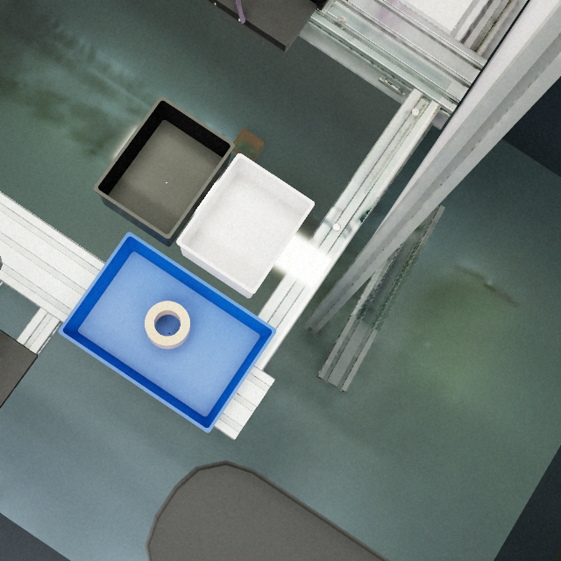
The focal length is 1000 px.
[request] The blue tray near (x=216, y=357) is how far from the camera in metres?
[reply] 1.2
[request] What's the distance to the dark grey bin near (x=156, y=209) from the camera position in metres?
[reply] 1.3
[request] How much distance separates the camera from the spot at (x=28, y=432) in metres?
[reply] 1.9
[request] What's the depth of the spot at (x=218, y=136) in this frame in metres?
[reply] 1.2
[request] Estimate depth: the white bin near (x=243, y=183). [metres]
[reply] 1.3
